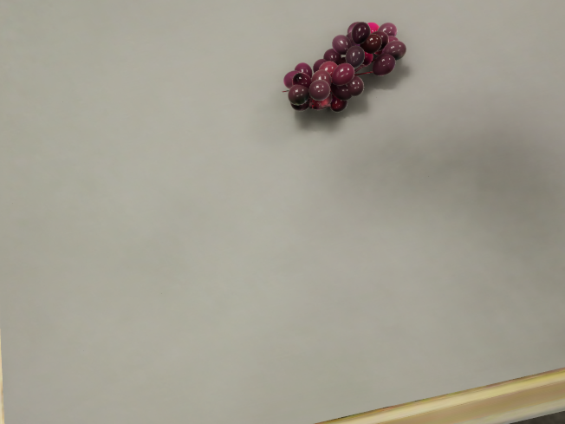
[request] Which of the point at (x=141, y=293) and the point at (x=295, y=32) is the camera farther from? Reply in plain English.
[reply] The point at (x=295, y=32) sits farther back.
[request] Depth difference? the point at (x=57, y=175) vs. the point at (x=224, y=412). Give it in inches. Reply in plain English.
[reply] Around 5.3 inches deeper.
[request] Checking: how far is the dark purple grapes at pixel (x=361, y=35) from my camera right now? Give it in inches. Reply in plain English.
[reply] 28.2 inches or so.
